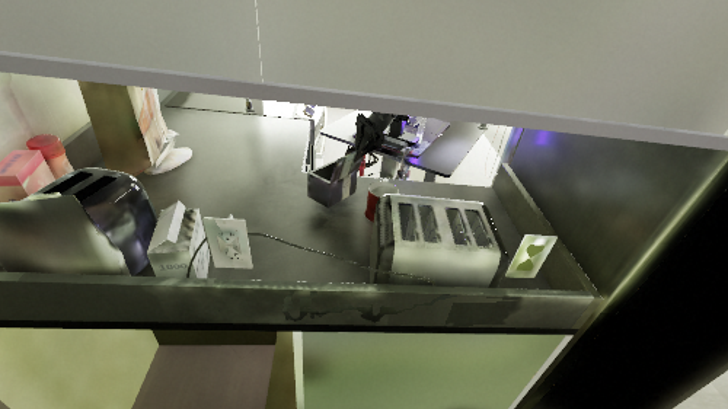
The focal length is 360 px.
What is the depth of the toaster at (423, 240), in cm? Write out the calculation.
Real span ≈ 29.5 cm
Endpoints: (371, 235), (505, 248)
Span in the image = √((505 - 371)² + (248 - 235)²) = 135 px
Depth = focal length × real span / span in the image = 360 × 29.5 / 135 = 78.7 cm
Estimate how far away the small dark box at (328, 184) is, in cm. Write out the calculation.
Real span ≈ 16.8 cm
Endpoints: (307, 194), (357, 172)
Span in the image = √((357 - 307)² + (194 - 172)²) = 55 px
Depth = focal length × real span / span in the image = 360 × 16.8 / 55 = 110.0 cm
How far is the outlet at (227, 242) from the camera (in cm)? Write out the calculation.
Real span ≈ 6.5 cm
Endpoints: (209, 245), (247, 239)
Span in the image = √((247 - 209)² + (245 - 239)²) = 38 px
Depth = focal length × real span / span in the image = 360 × 6.5 / 38 = 61.6 cm
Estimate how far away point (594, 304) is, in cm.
81.0
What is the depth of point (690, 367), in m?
1.063
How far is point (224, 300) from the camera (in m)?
0.699
